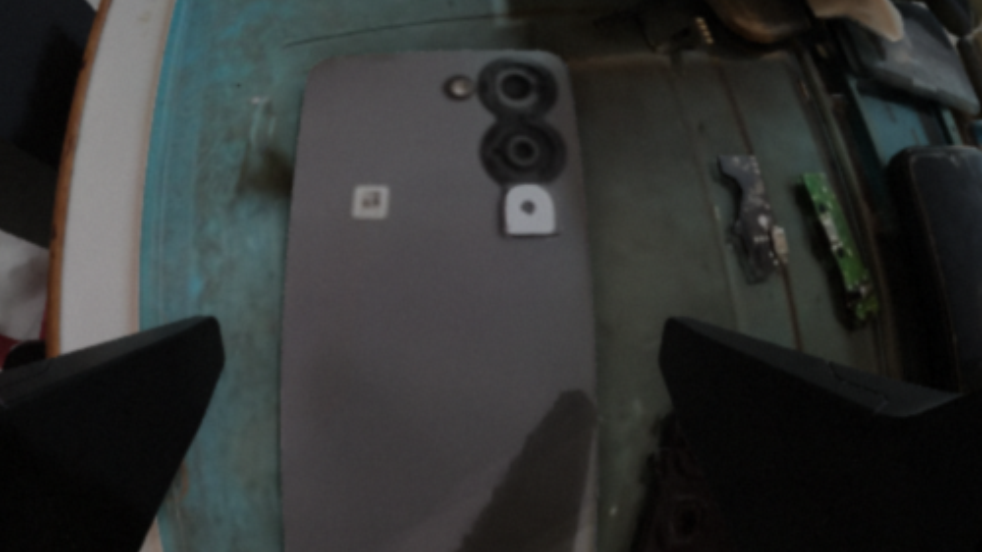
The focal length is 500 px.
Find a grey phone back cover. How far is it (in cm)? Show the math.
Location: (385, 319)
Opposite edges: (280, 358), (594, 358)
Span in the image = 594 - 280 = 314 px
Physical span ~ 7.3 cm
Distance = focal length * physical span / span in the image = 500 * 7.3 / 314 = 11.6 cm
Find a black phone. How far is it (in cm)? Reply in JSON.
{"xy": [979, 307], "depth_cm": 9.4}
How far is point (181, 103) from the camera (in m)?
0.13
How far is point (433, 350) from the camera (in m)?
0.11
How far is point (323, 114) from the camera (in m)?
0.13
